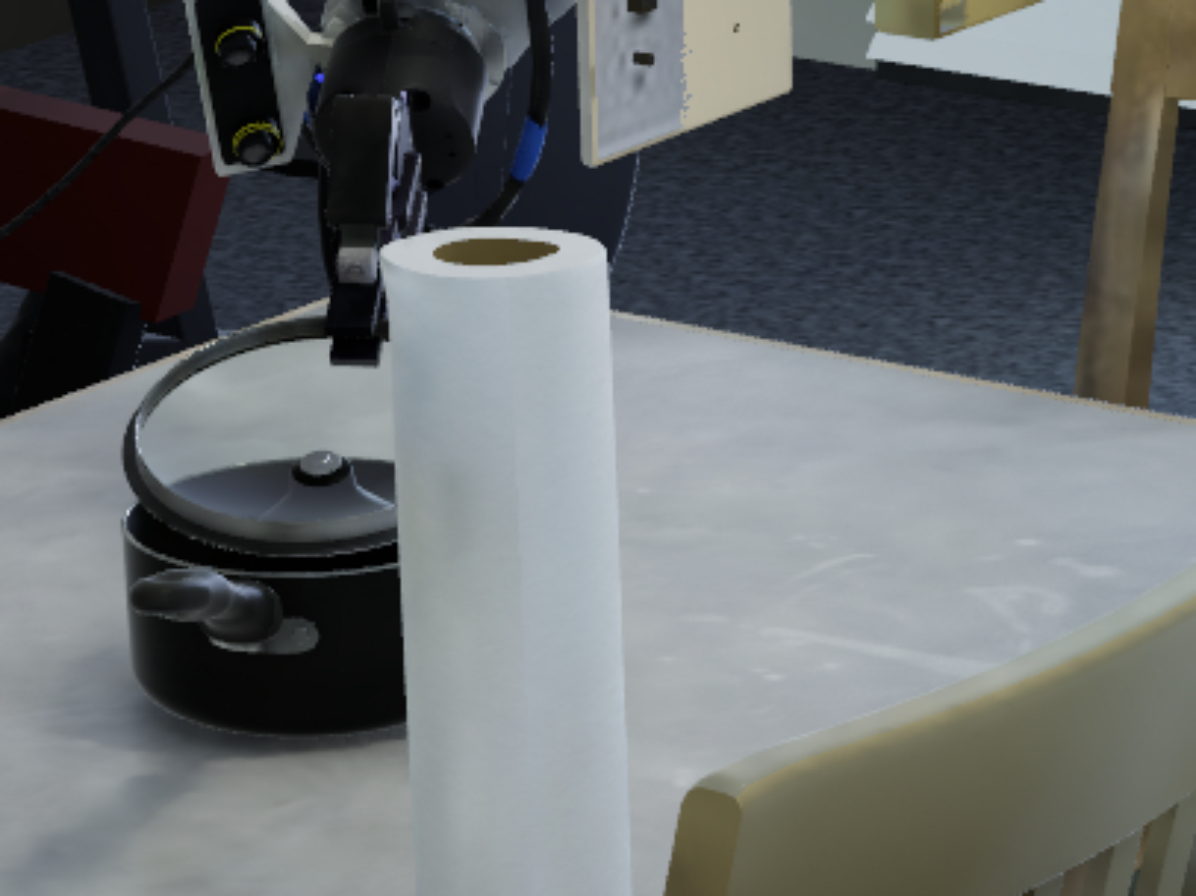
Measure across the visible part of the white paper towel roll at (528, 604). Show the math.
Real size ≈ 8.4 cm
Endpoints: (400, 611), (621, 599)
Size in pixels = √((621 − 400)² + (611 − 599)²) = 221 px
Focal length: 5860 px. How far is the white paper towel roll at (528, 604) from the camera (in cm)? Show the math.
Depth = focal length × real size ÷ size in pixels = 5860 × 8.4 ÷ 221 = 222.7 cm
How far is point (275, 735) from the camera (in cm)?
251.6
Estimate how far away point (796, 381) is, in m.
2.987
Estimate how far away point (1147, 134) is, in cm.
332.1
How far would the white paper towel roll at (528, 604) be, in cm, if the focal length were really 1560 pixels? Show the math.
Depth = focal length × real size ÷ size in pixels = 1560 × 8.4 ÷ 221 = 59.3 cm
